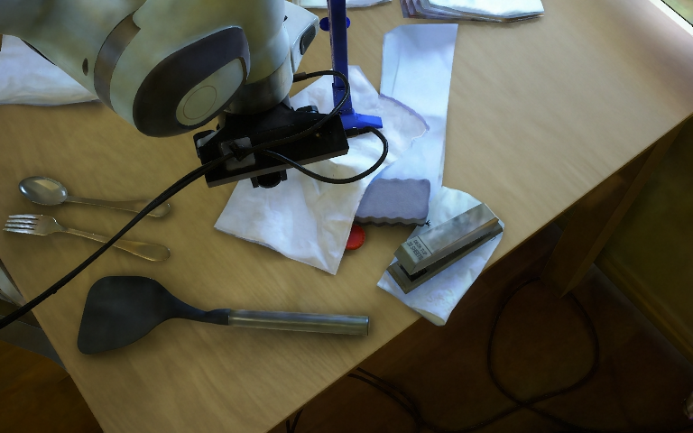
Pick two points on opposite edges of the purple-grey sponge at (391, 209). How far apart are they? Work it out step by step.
Physical size ~ 6.0 cm
Edges: (391, 178), (391, 227)
Apparent size = 227 - 178 = 49 px
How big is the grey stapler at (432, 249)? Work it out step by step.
Physical size ~ 13.9 cm
Edges: (392, 276), (492, 211)
Apparent size = sqrt((492 - 392)**2 + (276 - 211)**2) = 119 px
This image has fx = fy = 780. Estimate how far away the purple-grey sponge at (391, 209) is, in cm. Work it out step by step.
Depth = focal length * physical size / apparent size = 780 * 6.0 / 49 = 95.5 cm
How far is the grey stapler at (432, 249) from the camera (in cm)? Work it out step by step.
Depth = focal length * physical size / apparent size = 780 * 13.9 / 119 = 91.1 cm
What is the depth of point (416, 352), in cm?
164.2
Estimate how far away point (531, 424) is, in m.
1.570
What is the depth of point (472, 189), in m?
0.973
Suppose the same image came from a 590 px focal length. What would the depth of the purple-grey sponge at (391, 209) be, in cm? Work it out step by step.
Depth = focal length * physical size / apparent size = 590 * 6.0 / 49 = 72.2 cm
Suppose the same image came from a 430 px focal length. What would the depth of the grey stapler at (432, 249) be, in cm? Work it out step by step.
Depth = focal length * physical size / apparent size = 430 * 13.9 / 119 = 50.2 cm
